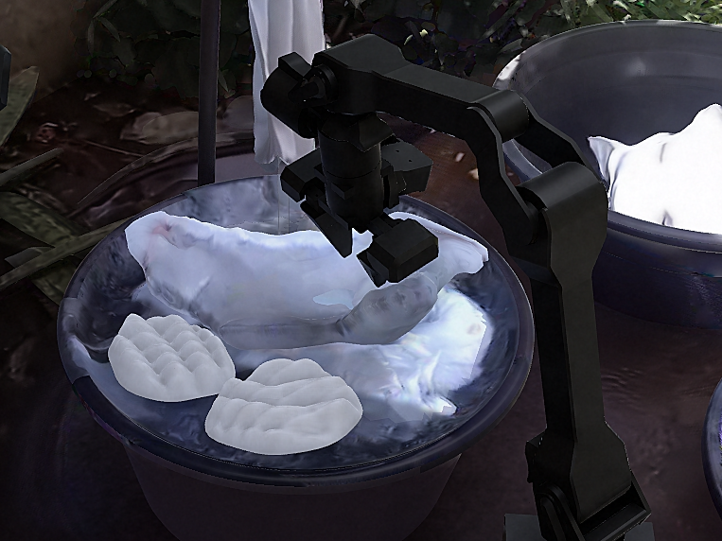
In this photo, of the surface at (x=205, y=289) and the long narrow leaf at pixel (x=92, y=236), the more distant one is the long narrow leaf at pixel (x=92, y=236).
The distance between the lens and the surface at (x=524, y=343) is 1.4 m.
How much farther the surface at (x=717, y=182) is than the surface at (x=428, y=346) from the camera: 0.4 m.
The front-to-back separation from the surface at (x=167, y=466) back to the surface at (x=636, y=93) is 0.7 m.
The surface at (x=545, y=404) is at a depth of 1.1 m.
The surface at (x=636, y=93) and the long narrow leaf at pixel (x=92, y=236) are 0.8 m apart.
